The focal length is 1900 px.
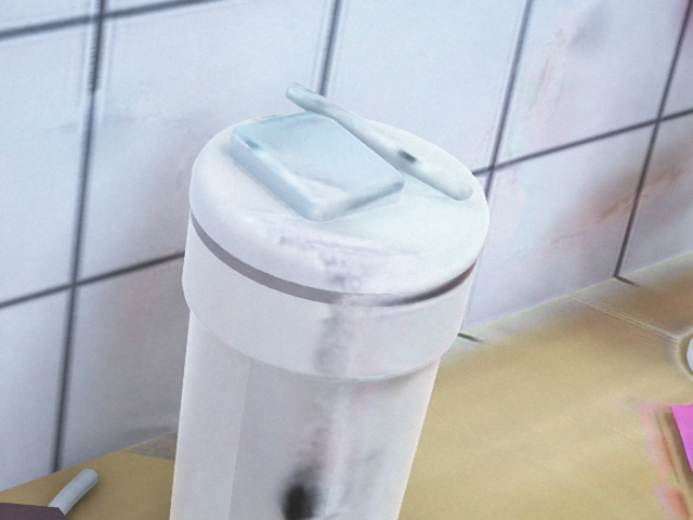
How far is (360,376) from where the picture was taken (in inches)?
22.94

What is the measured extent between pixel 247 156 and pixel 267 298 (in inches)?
1.88

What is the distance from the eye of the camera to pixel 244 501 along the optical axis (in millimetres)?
618

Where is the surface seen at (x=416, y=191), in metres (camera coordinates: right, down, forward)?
(0.022, -0.022, 0.597)

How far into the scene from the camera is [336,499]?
0.616 m

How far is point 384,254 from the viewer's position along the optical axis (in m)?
0.563

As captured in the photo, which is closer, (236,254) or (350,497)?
(236,254)

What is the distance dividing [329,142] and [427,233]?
4.7 cm

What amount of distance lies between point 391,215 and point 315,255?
35 millimetres

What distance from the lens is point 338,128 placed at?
1.990 feet

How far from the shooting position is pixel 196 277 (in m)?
0.593

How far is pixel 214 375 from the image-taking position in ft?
1.980

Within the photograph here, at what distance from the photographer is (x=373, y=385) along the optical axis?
1.941 feet

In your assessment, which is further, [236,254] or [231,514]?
[231,514]

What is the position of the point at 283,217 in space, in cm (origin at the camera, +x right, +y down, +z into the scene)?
(-1.9, -1.3, 57.0)

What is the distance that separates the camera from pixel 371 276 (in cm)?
56.1

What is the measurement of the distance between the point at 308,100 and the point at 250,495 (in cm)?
12.9

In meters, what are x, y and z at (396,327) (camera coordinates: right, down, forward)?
(0.015, 0.021, 0.577)

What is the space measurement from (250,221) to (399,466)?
0.359 ft

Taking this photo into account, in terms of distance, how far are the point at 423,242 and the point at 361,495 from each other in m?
0.097
